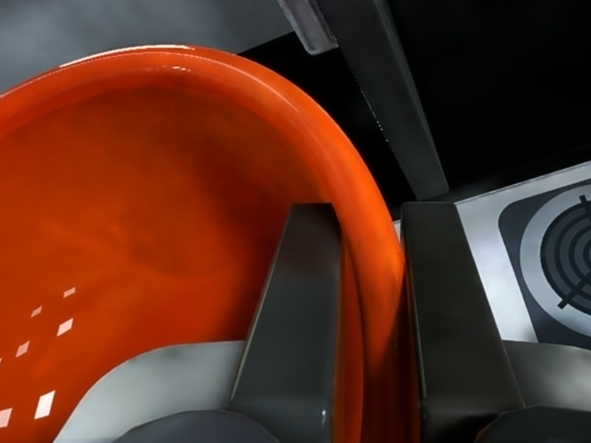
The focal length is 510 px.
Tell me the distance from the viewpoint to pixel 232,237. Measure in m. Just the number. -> 0.113
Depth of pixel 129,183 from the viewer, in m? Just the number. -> 0.111
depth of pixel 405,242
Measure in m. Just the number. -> 0.056
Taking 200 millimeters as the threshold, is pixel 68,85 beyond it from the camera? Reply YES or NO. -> NO
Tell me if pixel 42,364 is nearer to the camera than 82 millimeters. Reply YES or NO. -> NO
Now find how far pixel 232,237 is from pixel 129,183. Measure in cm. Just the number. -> 2.4
